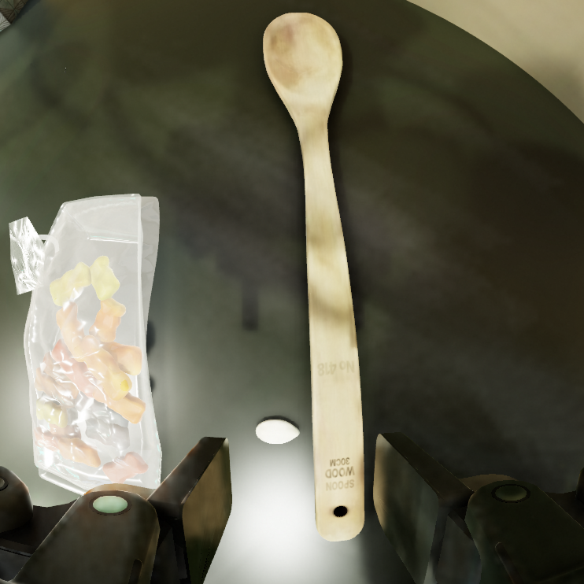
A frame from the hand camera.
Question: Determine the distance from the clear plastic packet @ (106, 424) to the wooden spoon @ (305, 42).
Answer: My estimate is 0.228 metres.

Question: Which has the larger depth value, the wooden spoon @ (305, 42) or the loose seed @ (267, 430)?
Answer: The wooden spoon is farther.

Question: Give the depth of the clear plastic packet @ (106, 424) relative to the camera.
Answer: I'd say 0.105 metres.

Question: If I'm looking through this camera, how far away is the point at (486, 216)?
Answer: The camera is 0.144 metres from the point at (486, 216).

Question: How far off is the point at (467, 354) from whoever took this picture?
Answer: The camera is 0.135 metres from the point at (467, 354).

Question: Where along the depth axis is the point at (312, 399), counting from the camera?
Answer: About 0.124 metres from the camera.

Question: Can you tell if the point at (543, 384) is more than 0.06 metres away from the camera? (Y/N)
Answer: Y

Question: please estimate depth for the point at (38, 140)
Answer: 0.149 metres, roughly.

